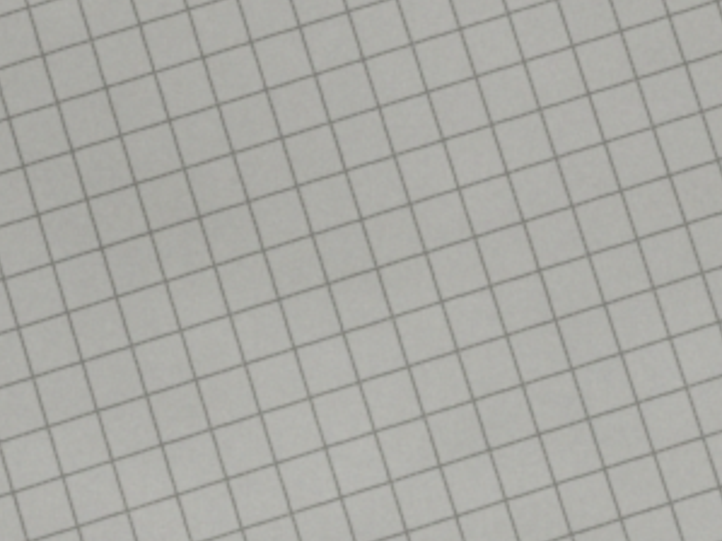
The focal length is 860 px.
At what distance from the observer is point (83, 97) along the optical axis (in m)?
0.14

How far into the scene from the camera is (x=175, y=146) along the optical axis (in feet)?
0.44

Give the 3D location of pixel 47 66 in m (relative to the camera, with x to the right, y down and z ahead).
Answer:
(-0.050, -0.032, 0.135)

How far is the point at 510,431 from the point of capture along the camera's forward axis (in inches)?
5.28

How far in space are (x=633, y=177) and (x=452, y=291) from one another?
3.4 centimetres

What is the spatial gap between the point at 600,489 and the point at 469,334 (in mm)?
31

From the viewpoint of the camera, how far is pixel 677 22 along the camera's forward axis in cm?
13.8

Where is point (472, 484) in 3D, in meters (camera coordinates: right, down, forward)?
(0.017, 0.033, 0.134)

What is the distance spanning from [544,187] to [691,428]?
44 millimetres

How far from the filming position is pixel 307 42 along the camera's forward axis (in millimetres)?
136

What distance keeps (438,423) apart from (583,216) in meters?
0.04

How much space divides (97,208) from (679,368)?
9.4 cm

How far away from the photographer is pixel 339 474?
0.436 ft

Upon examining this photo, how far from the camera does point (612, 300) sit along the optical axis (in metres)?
0.14

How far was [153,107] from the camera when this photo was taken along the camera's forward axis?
13.5 cm

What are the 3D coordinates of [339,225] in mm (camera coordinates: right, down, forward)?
(-3, -7, 135)

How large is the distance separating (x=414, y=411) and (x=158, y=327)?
0.137ft

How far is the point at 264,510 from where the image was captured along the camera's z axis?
132 millimetres
